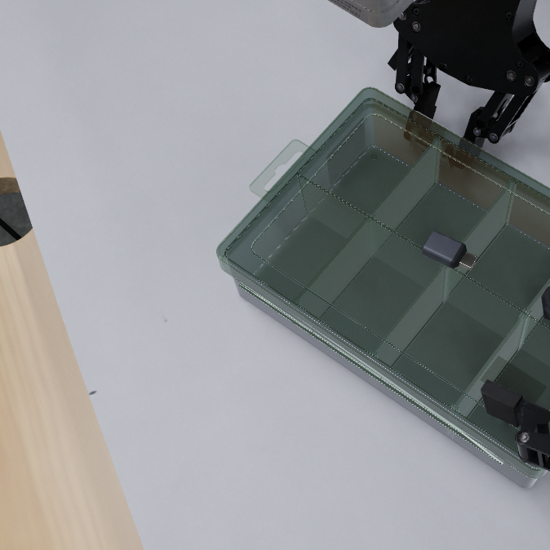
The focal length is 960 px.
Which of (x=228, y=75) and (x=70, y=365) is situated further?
(x=228, y=75)

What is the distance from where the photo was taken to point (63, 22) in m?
0.65

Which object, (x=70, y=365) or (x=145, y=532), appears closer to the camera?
(x=145, y=532)

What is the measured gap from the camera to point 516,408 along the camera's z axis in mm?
412

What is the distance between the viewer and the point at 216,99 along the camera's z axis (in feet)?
1.98

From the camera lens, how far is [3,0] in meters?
0.66

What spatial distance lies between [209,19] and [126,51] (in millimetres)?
57

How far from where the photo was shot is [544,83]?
58.4 centimetres

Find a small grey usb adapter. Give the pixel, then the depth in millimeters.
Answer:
[438,243], 470 millimeters

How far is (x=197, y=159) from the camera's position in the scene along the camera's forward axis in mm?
583

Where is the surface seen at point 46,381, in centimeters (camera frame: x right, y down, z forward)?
(-12.8, 6.0, 54.5)

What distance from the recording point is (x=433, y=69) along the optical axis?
54.7 centimetres

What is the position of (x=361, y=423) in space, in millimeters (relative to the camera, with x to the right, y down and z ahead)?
(45, 76, 488)

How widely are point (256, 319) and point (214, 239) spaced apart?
5.8 centimetres

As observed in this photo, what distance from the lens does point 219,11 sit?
0.64 metres

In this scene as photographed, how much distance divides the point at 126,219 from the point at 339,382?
163 millimetres

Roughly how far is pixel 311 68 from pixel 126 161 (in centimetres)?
12.9
